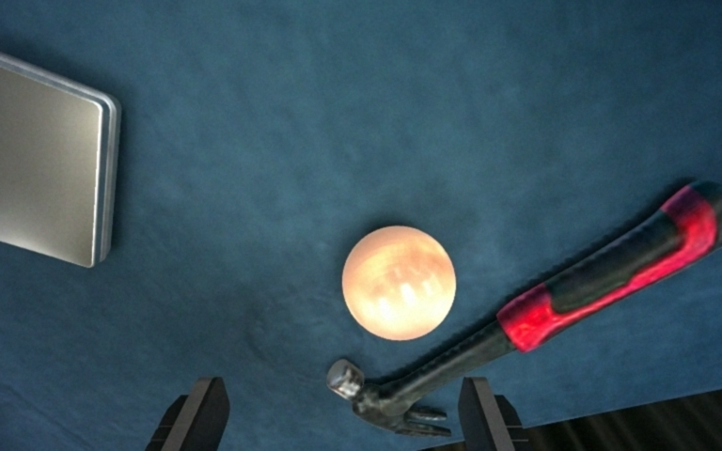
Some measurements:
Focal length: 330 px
gripper to the ball near 395,293: go left or go right? Reply in plain English. -> Looks like right.
Is 10 centimetres more than the distance from the fingertips to the point at 683,293? True or false? -> False.
Measure the sideways offset of the point at 17,86 from the jaws. Reply in plain English. -> Best guess: 14.8 centimetres left.
Tell me whether the jaws would still fall short of the ball near 395,293 once pushed 6.4 centimetres along their axis. True or false? -> False.
Give me the fingertip distance to the point at 60,33. Reply in plain English. -> The fingertips are 20.2 centimetres from the point at 60,33.
Should the arm shift up or down, in the image from its camera, to be aimed at the point at 17,86? Reply in plain English. -> Nudge it up.
camera image wise should i go up or down to be aiming at the ball near 395,293
Reply in plain English. -> In the picture, up.
Forward distance along the approach axis, fingertips to the point at 17,86? Reply in plain English. -> It's 7.6 centimetres.
